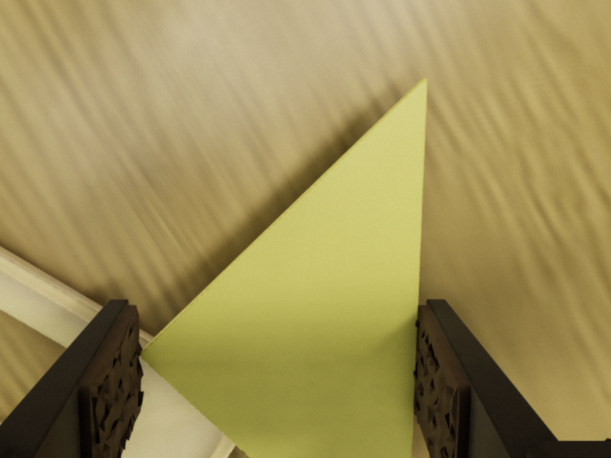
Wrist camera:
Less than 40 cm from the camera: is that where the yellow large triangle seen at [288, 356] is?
Yes

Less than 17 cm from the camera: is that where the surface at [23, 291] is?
No

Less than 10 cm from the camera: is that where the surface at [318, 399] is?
No

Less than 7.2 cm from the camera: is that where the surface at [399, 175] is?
No

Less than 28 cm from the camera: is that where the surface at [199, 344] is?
Yes

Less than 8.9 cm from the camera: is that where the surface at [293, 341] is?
No

